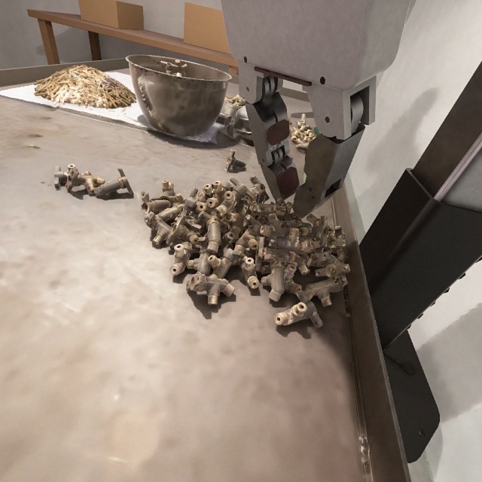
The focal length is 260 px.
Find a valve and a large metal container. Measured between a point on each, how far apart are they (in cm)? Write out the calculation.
Valve: pixel (179, 230), depth ~ 27.8 cm
Large metal container: pixel (194, 102), depth ~ 48.7 cm
Gap in the image plane ~ 24.6 cm
Depth gap = 48.7 - 27.8 = 20.9 cm
Total distance = sqrt(gap in the image plane**2 + depth gap**2) = sqrt(24.6**2 + 20.9**2) = 32.3 cm
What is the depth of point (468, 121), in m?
0.39
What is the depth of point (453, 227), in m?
0.43
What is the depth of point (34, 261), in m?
0.25
